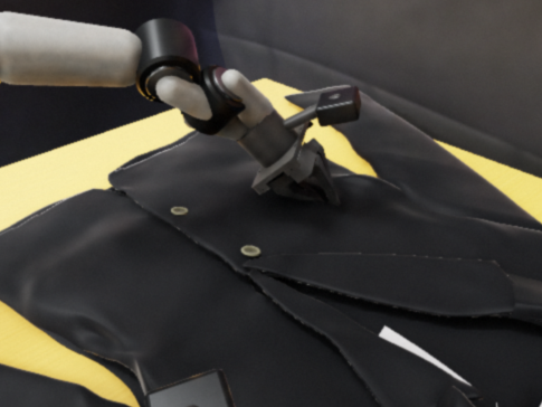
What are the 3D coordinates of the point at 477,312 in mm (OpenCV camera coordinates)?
(186, 99, 424)

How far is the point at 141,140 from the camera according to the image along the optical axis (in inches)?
31.19

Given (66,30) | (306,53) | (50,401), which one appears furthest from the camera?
(306,53)

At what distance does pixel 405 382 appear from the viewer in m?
0.36

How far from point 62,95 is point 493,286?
0.99m

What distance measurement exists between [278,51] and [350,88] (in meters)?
0.78

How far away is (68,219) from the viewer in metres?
0.58

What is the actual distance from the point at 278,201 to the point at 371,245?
122mm

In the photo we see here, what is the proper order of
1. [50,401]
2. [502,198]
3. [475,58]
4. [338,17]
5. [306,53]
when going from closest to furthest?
1. [50,401]
2. [502,198]
3. [475,58]
4. [338,17]
5. [306,53]

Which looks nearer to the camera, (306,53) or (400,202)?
(400,202)

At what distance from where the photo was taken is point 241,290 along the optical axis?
0.48 m

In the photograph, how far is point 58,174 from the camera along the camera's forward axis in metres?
0.71

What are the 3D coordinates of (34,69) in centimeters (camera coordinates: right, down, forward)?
(-20.7, -11.7, 39.4)

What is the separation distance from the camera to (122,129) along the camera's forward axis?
83.4 cm

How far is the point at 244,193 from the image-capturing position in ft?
1.90

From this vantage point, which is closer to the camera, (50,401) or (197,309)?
(50,401)

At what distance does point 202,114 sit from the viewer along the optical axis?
0.46 meters

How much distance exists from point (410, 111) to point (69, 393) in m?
0.83

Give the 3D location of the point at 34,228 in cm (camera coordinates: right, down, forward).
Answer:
(-30.2, 3.2, 57.2)

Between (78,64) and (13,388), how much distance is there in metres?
0.29

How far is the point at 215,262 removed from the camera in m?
0.50

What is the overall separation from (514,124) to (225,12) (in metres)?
0.85

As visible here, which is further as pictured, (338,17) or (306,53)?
(306,53)
